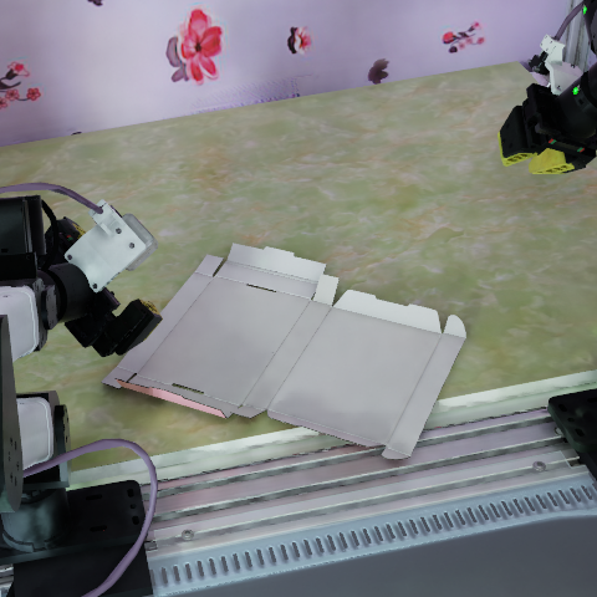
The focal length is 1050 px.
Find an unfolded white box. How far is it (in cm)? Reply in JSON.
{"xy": [382, 356], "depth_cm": 115.1}
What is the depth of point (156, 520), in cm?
101.2
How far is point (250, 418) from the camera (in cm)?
107.2
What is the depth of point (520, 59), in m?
1.68
